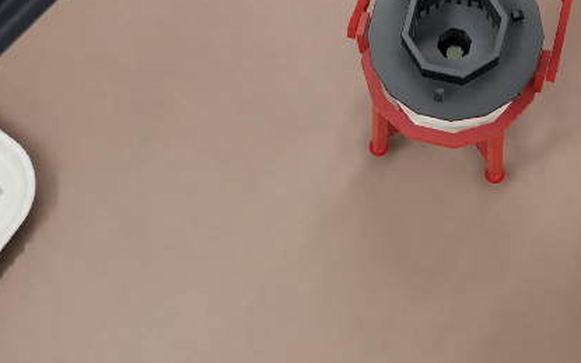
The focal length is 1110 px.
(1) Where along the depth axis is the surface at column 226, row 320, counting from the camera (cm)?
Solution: Estimated at 60.9 centimetres.
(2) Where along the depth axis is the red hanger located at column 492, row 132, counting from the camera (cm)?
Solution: Estimated at 52.4 centimetres.
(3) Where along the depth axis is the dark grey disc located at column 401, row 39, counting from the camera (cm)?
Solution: Estimated at 50.9 centimetres.
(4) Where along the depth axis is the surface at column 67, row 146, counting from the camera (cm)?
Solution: Estimated at 64.3 centimetres.
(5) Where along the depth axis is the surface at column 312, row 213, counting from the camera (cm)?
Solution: Estimated at 61.6 centimetres.
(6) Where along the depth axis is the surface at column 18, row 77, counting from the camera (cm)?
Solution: Estimated at 65.7 centimetres.
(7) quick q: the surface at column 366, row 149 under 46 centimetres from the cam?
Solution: No.
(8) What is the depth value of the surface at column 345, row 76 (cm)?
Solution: The depth is 63.0 centimetres.
